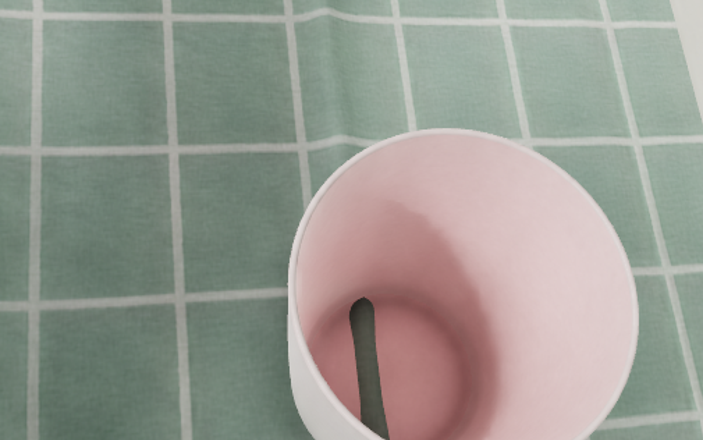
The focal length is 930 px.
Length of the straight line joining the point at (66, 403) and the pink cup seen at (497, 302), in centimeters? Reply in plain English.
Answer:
Straight line: 11.9 cm.
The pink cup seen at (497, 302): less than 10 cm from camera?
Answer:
no
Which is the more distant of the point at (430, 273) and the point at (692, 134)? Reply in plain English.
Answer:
That's the point at (692, 134).
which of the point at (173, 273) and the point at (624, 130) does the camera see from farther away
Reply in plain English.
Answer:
Looks like the point at (624, 130).
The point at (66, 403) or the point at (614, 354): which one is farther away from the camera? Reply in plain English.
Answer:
Farther: the point at (66, 403)
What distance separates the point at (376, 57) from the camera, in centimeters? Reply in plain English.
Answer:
The camera is 30.9 cm from the point at (376, 57).
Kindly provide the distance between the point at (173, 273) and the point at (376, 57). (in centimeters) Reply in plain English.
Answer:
~10.0 cm
